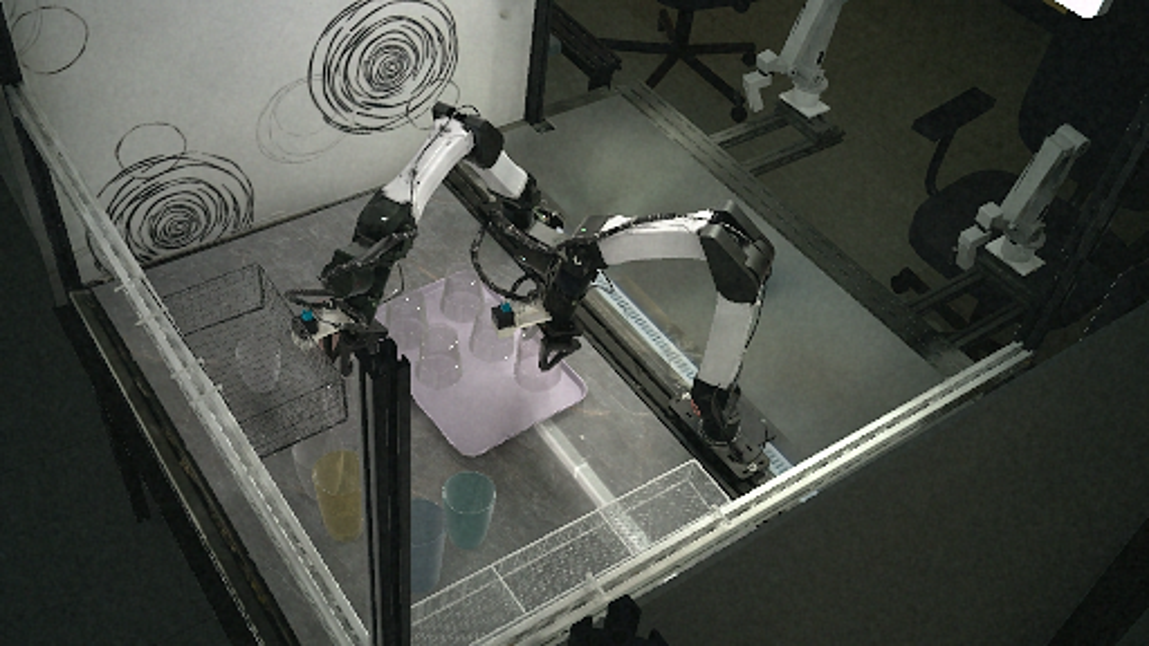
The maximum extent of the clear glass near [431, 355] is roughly 0.1 m.
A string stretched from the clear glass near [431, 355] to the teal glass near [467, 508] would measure 0.3 m.
